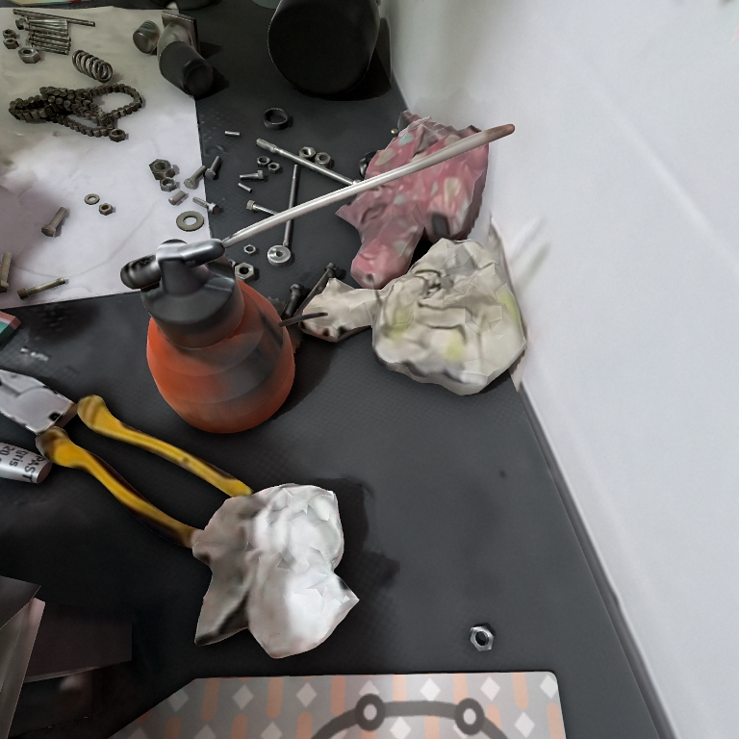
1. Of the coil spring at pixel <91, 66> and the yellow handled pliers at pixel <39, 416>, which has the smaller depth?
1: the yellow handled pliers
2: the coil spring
1
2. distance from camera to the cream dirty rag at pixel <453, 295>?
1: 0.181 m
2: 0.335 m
2
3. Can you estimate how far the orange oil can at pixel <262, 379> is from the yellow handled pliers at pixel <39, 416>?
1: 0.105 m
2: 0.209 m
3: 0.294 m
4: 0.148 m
4
